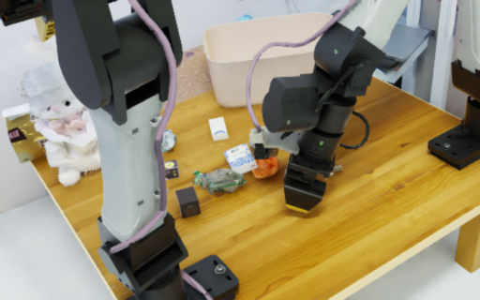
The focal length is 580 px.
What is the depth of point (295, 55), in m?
1.106
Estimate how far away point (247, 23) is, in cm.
126.3
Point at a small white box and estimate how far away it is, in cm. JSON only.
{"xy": [217, 127], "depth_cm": 109.7}
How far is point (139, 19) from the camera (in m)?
0.505
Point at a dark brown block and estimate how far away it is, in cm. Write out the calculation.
Pixel: (186, 206)
Edges: (184, 188), (191, 216)
Size in the image = sqrt((191 - 184)**2 + (216 - 188)**2) = 29 px
True size ~ 4.9 cm
Distance from the camera = focal length * true size / size in the image = 580 * 4.9 / 29 = 98.0 cm
